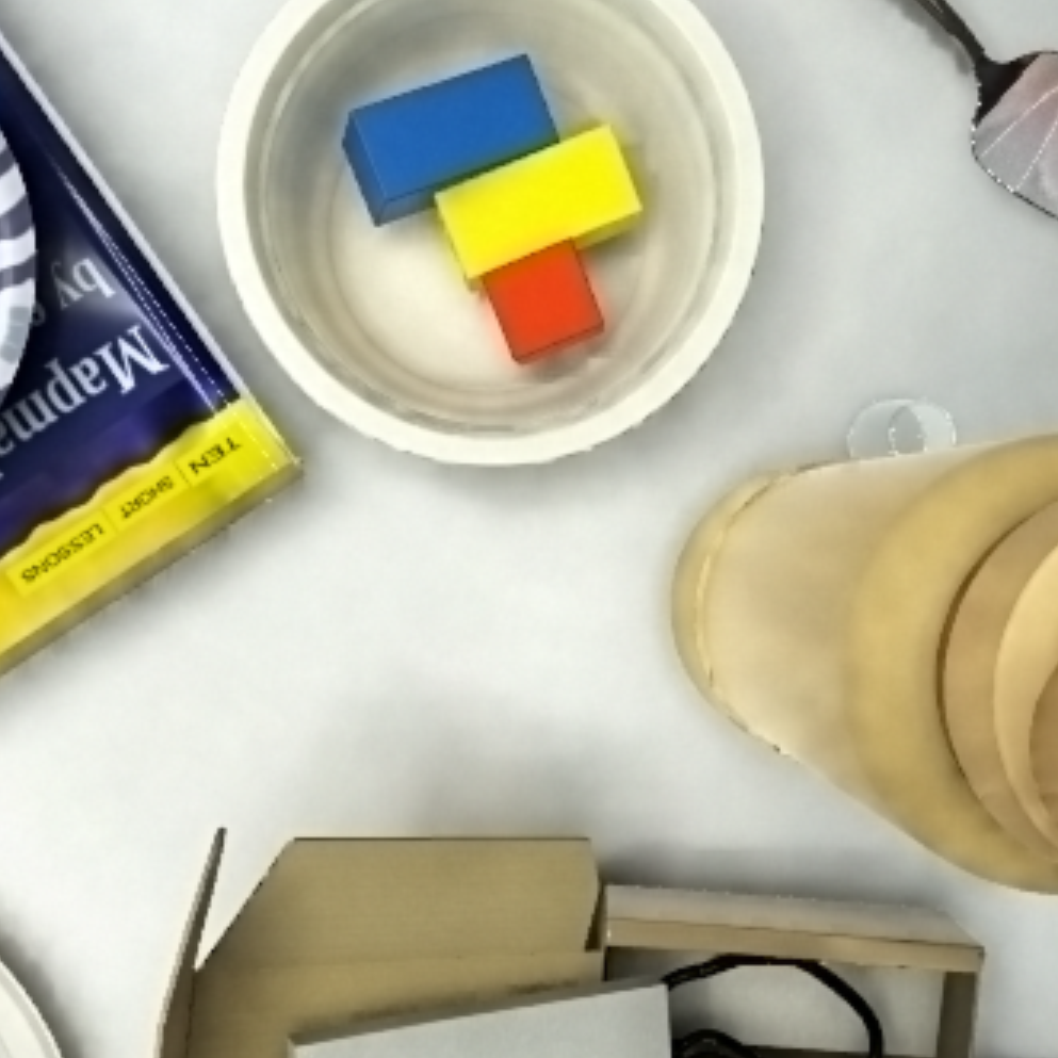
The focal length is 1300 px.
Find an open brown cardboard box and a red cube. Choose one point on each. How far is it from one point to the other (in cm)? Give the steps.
Open brown cardboard box: at (359, 941), depth ≈ 36.8 cm
Red cube: at (551, 276), depth ≈ 39.6 cm
Difference in the image plane ≈ 20.2 cm
Depth difference = 39.6 - 36.8 = 2.8 cm
Straight-line distance = sqrt(difference in the image plane^2 + depth difference^2) = sqrt(20.2^2 + 2.8^2) = 20.4 cm
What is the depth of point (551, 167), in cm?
39.7
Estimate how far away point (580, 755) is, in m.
0.442
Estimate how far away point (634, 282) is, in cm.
42.9
